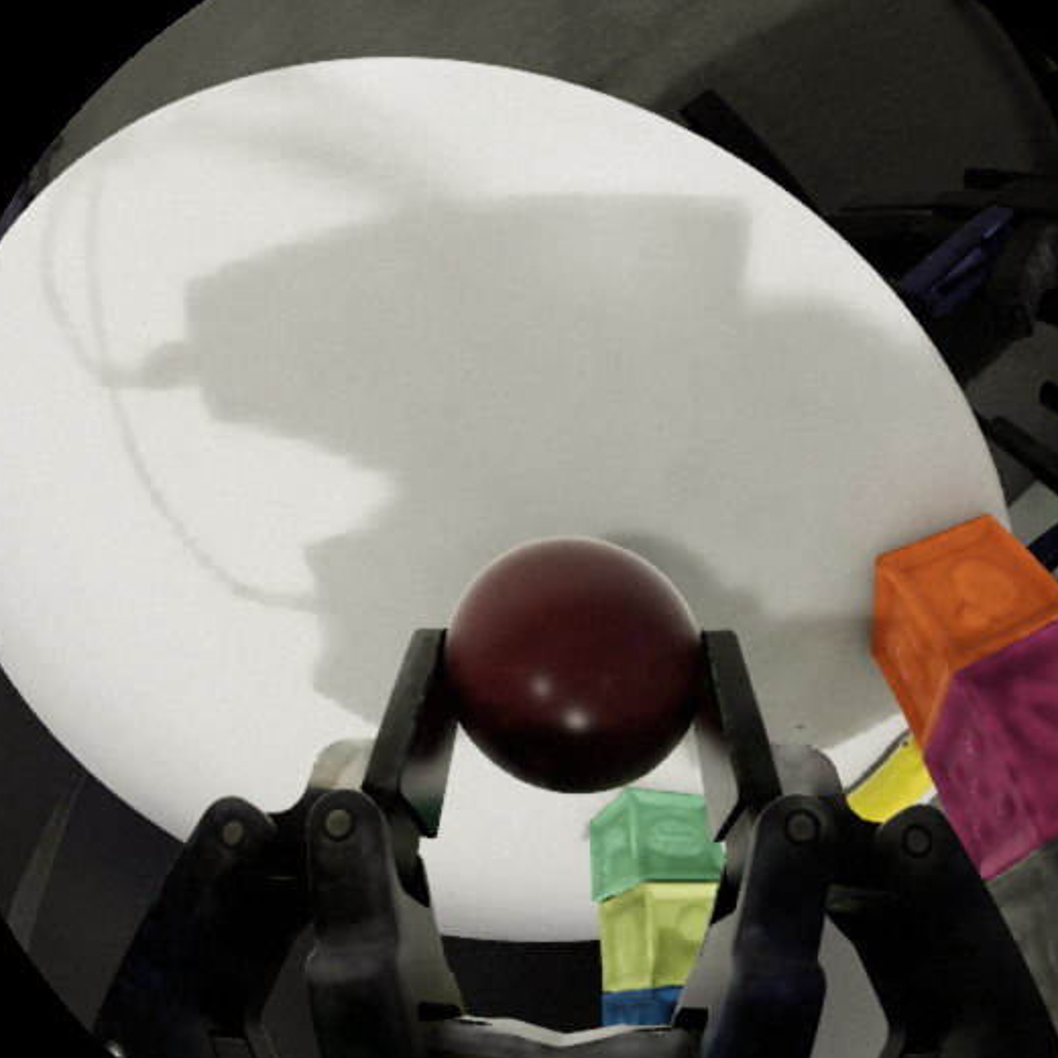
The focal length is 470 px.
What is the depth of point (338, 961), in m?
0.035
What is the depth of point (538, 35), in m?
0.412
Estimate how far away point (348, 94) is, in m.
0.058
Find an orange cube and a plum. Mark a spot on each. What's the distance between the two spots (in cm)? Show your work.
Orange cube: pixel (945, 574), depth ≈ 12.4 cm
Plum: pixel (619, 688), depth ≈ 7.3 cm
Offset in the image plane ≈ 11.3 cm
Depth offset = 12.4 − 7.3 = 5.1 cm
Total distance = √(offset in the image plane² + depth offset²) = √(11.3² + 5.1²) = 12.4 cm
